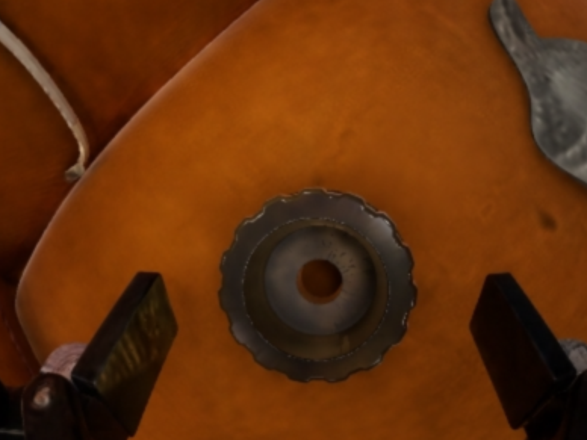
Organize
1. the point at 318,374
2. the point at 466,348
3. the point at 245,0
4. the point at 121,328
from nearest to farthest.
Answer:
the point at 121,328 → the point at 318,374 → the point at 466,348 → the point at 245,0

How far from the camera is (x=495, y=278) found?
70 millimetres

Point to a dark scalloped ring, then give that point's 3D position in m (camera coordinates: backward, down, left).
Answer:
(253, 272), at (-0.098, 0.016, 0.012)

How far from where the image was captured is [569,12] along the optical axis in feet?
0.35

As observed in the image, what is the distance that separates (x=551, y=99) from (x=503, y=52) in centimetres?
3.1

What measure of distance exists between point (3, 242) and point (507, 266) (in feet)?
0.92

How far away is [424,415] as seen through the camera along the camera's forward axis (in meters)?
0.11

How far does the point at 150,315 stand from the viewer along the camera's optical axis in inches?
2.87

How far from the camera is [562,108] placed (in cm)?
10.0

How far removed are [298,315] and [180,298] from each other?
0.175 feet

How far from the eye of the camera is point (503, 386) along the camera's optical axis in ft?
0.19

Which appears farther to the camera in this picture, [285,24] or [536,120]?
[285,24]

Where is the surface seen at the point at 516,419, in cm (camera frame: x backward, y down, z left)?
(-5.1, 4.6, -4.8)

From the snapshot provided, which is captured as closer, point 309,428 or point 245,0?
point 309,428

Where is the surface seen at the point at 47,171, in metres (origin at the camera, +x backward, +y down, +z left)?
(-0.150, -0.025, 0.143)

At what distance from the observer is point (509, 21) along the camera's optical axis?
0.11 m

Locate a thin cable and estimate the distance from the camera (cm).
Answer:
[23, 50], 7.6 cm

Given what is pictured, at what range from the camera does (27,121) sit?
115 millimetres

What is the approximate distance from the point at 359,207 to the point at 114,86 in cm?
14.5
